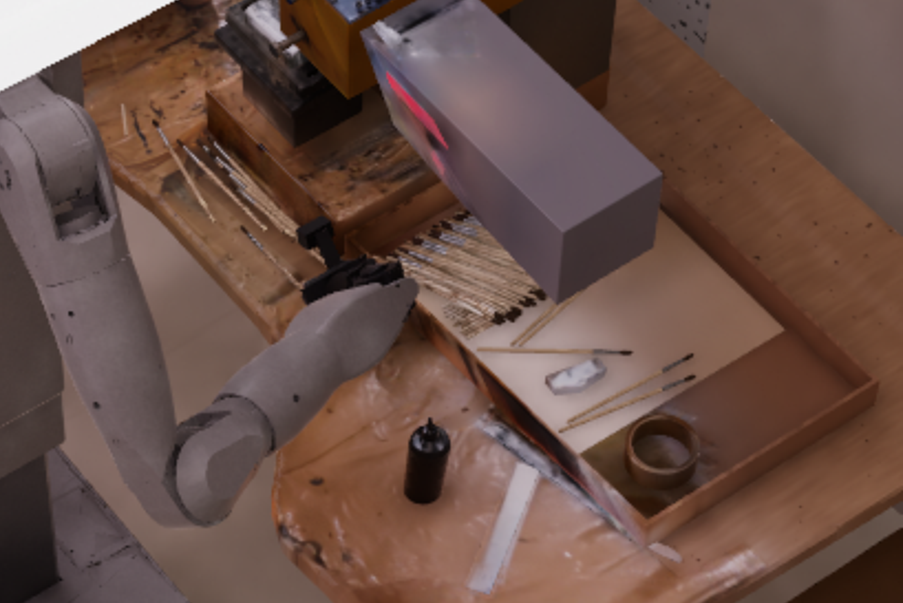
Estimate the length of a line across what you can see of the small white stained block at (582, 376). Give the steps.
Actual size ≈ 8.1 cm
Edges: (550, 388), (606, 368)
Size in pixels = sqrt((606 - 550)^2 + (388 - 368)^2) = 59 px
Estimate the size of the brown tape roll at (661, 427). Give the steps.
Actual size ≈ 10.3 cm
Edges: (661, 413), (661, 490)
Size in pixels = 490 - 413 = 77 px
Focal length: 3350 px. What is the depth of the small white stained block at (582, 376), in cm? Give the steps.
Distance = focal length * actual size / size in pixels = 3350 * 8.1 / 59 = 459.9 cm
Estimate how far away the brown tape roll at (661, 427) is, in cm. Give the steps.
Distance = focal length * actual size / size in pixels = 3350 * 10.3 / 77 = 448.1 cm
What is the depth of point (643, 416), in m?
4.325
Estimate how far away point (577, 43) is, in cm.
449.2
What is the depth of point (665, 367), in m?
4.364
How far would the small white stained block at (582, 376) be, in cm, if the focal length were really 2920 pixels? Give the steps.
Distance = focal length * actual size / size in pixels = 2920 * 8.1 / 59 = 400.9 cm
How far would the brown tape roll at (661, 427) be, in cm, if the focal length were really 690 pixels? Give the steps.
Distance = focal length * actual size / size in pixels = 690 * 10.3 / 77 = 92.3 cm
